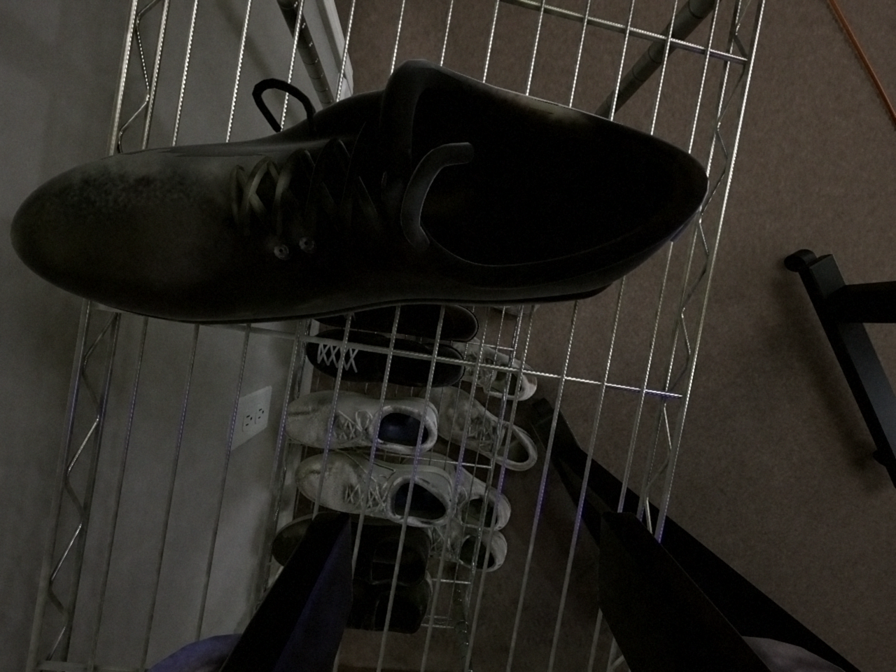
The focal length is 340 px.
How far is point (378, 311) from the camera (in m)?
0.620
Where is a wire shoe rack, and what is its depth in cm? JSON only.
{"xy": [702, 8], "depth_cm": 28.2}
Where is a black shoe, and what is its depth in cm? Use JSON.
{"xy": [112, 229], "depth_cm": 14.3}
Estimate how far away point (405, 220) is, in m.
0.118
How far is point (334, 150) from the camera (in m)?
0.122
